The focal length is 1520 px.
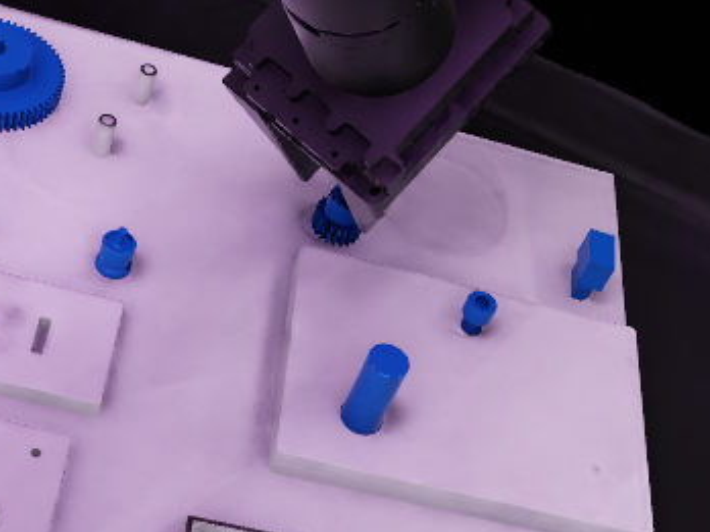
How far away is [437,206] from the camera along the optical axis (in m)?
0.692

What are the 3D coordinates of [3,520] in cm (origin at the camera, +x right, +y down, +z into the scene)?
(-11.6, 8.4, 51.7)

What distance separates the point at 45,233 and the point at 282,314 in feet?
0.327

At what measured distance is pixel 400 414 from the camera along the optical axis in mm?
589

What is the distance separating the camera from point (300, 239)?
65.3 cm

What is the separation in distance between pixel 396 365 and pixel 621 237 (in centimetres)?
21.0

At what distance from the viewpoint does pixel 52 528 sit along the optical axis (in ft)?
1.738

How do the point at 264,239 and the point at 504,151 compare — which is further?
the point at 504,151

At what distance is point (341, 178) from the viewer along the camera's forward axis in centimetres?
56.0

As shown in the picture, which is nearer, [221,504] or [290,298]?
[221,504]

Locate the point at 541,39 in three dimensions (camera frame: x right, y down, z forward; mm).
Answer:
(70, -86, 570)

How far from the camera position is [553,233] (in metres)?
0.704

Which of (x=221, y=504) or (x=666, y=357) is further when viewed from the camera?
(x=666, y=357)

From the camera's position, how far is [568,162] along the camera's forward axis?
75.2 centimetres

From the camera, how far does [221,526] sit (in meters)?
0.526

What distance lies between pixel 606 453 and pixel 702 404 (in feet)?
0.273

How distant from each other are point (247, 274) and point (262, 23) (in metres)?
0.116
